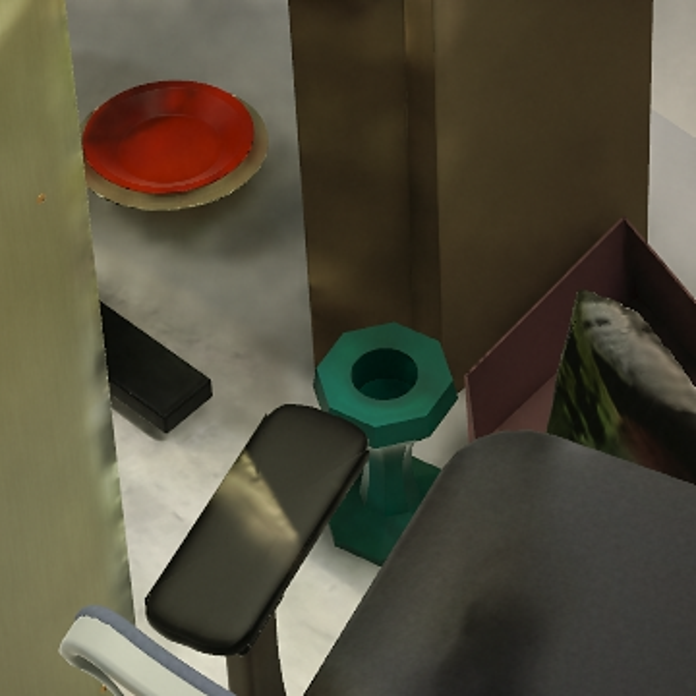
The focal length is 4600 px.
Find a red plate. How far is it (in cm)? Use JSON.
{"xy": [182, 118], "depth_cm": 486.1}
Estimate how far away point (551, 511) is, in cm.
388.6
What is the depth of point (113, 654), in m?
3.199
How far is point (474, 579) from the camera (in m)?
3.847
